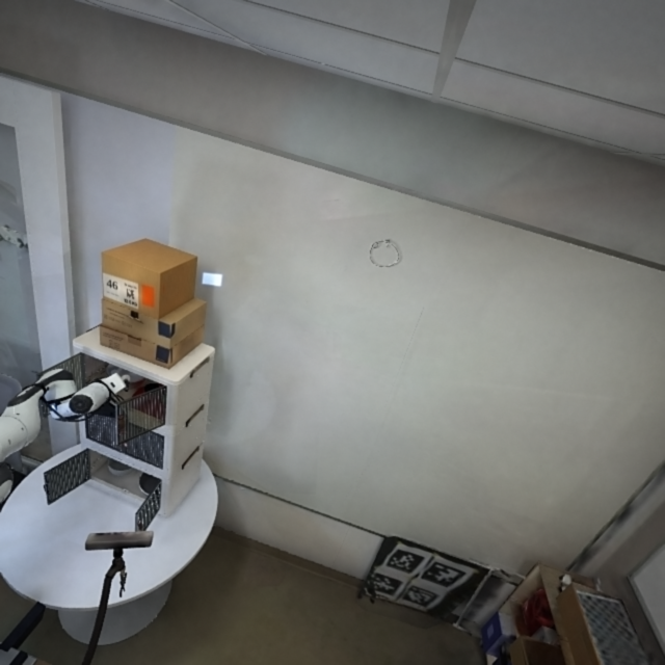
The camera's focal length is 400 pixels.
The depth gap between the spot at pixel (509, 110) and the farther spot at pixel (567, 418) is 0.70 m.
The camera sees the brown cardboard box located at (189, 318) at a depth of 1.58 m.
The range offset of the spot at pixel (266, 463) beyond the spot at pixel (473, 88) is 1.37 m.
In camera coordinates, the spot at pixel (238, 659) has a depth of 2.09 m.
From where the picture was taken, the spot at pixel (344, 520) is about 2.29 m away.
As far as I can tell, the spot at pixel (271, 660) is 2.12 m from the camera.
